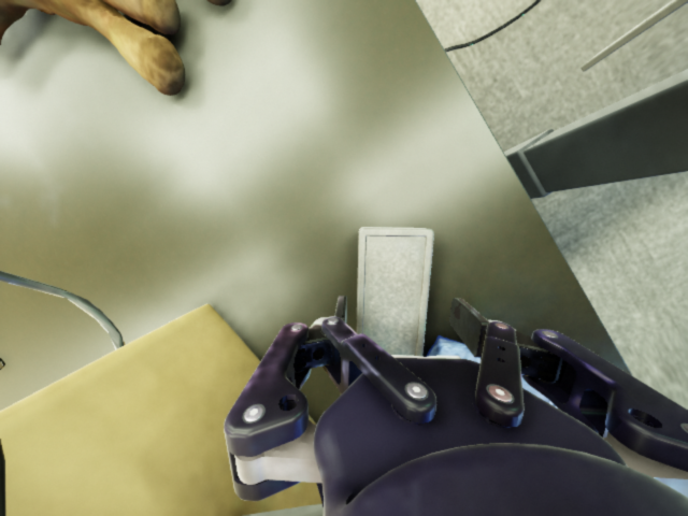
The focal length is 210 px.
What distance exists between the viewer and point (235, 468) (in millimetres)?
66

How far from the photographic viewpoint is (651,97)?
0.19 m

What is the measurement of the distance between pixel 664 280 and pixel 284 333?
148.3 cm

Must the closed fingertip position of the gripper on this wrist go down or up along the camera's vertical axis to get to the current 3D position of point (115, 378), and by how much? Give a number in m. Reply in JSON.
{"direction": "down", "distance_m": 0.033}

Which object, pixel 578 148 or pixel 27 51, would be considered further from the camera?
pixel 578 148

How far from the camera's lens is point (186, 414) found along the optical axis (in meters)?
0.13

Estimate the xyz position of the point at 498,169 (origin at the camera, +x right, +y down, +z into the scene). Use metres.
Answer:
(0.119, -0.068, 0.165)

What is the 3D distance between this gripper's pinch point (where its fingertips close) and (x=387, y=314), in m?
0.01

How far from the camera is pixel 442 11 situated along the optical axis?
75.2 centimetres

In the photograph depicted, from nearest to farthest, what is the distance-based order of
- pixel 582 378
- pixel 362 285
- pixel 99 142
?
pixel 582 378 → pixel 362 285 → pixel 99 142

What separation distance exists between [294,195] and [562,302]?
241mm

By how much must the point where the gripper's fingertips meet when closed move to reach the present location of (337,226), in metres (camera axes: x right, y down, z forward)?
(-0.047, -0.062, 0.014)

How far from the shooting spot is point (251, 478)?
0.203 feet

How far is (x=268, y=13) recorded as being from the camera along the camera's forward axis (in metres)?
0.16

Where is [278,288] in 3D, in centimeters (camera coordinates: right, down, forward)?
(-6.0, 2.8, 19.6)

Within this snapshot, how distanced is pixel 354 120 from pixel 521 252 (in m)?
0.17

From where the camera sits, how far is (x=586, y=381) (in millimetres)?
83

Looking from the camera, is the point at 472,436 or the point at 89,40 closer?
the point at 472,436

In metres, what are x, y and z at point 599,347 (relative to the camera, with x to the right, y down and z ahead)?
(0.216, 0.076, 0.181)

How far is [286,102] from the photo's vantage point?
16.9 centimetres

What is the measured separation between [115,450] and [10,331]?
0.916 ft

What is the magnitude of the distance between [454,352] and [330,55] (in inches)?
9.77

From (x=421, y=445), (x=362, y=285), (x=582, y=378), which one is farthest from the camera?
(x=362, y=285)

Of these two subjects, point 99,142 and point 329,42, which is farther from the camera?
point 99,142

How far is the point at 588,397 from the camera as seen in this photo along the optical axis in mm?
85

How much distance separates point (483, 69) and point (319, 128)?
982 mm

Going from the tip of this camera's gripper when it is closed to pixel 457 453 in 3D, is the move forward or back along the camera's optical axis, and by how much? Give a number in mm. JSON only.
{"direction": "back", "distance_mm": 132}
